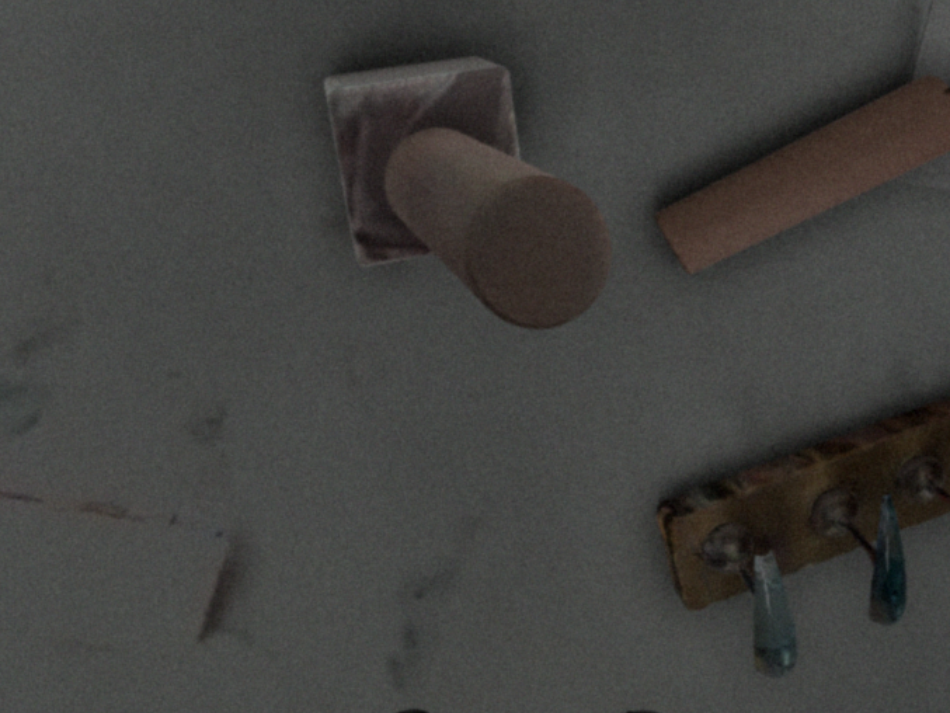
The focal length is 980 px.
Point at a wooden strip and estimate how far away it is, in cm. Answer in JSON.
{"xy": [830, 501], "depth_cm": 20.4}
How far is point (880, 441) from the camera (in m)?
0.208
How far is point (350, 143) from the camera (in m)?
0.145
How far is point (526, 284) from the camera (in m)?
0.086
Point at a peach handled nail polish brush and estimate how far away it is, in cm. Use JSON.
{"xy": [771, 191], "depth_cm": 18.1}
